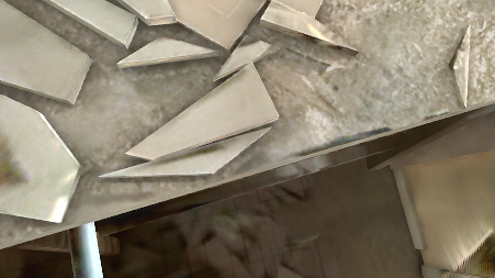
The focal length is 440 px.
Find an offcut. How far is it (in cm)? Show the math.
Pixel: (20, 36)
Edge pixels: (22, 89), (46, 28)
Size in pixels = √((46 - 22)² + (89 - 28)²) = 66 px
Actual size ≈ 5.6 cm
Depth = focal length × actual size / size in pixels = 440 × 5.6 / 66 = 37.3 cm
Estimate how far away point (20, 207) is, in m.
0.333
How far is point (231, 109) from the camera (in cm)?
37.6
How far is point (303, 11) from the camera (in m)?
0.416
